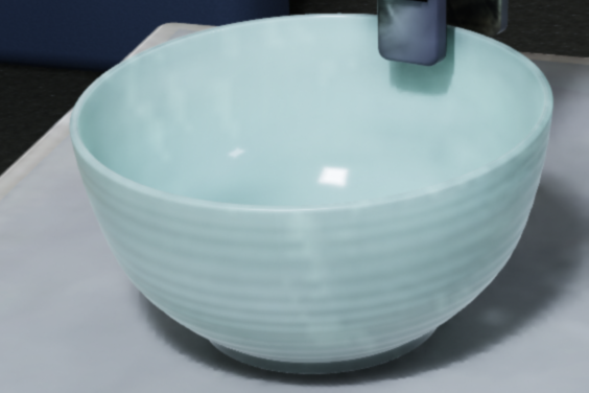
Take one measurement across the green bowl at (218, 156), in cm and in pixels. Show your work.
Physical size: about 13.4 cm
Edges: (86, 193), (535, 193)
Size in pixels = 535 - 86 = 449 px
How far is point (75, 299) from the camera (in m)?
0.903
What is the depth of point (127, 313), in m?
0.892
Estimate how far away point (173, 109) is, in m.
0.904
